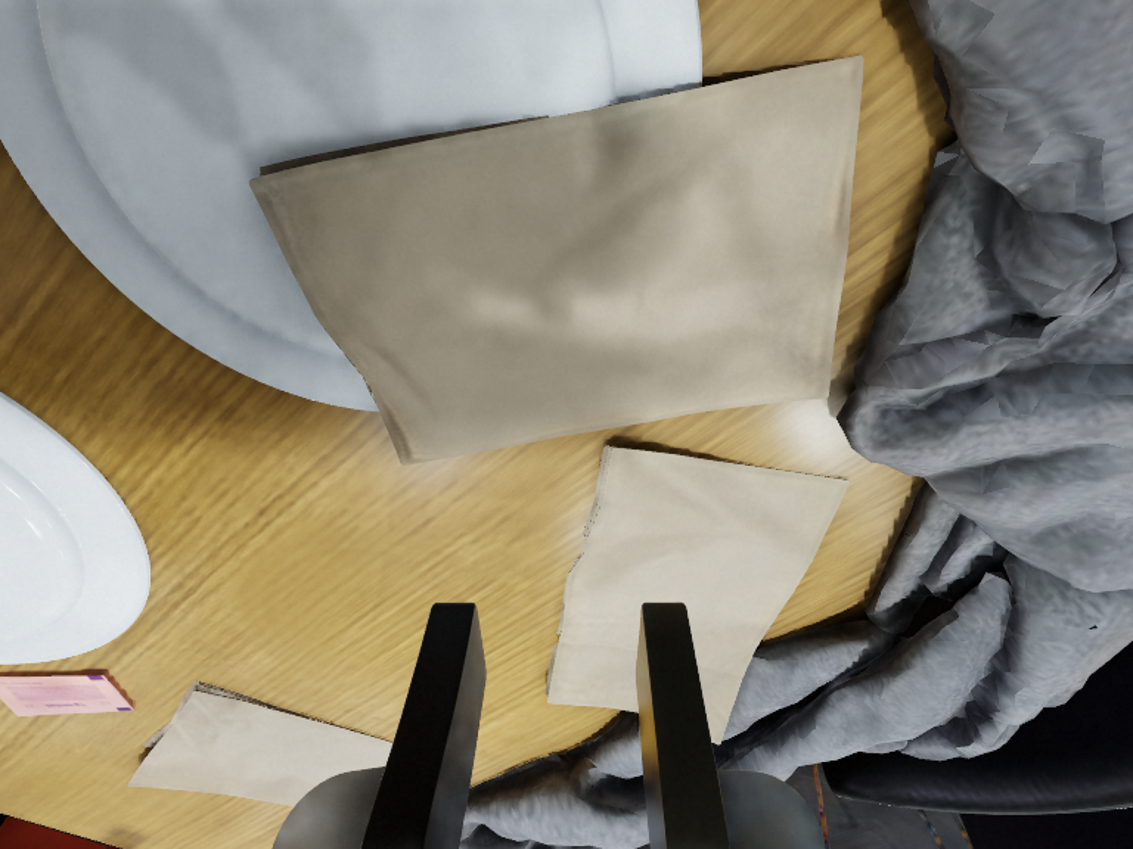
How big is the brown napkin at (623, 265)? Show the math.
Physical size: about 16.2 cm
Opposite edges: (318, 321), (849, 225)
Apparent size = sqrt((849 - 318)^2 + (321 - 225)^2) = 540 px
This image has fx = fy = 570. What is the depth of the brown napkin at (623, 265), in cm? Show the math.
Distance = focal length * physical size / apparent size = 570 * 16.2 / 540 = 17.1 cm
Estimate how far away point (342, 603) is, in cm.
26.5
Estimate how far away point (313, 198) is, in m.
0.149
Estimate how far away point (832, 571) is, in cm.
26.5
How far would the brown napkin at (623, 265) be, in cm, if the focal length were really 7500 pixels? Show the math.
Distance = focal length * physical size / apparent size = 7500 * 16.2 / 540 = 225.0 cm
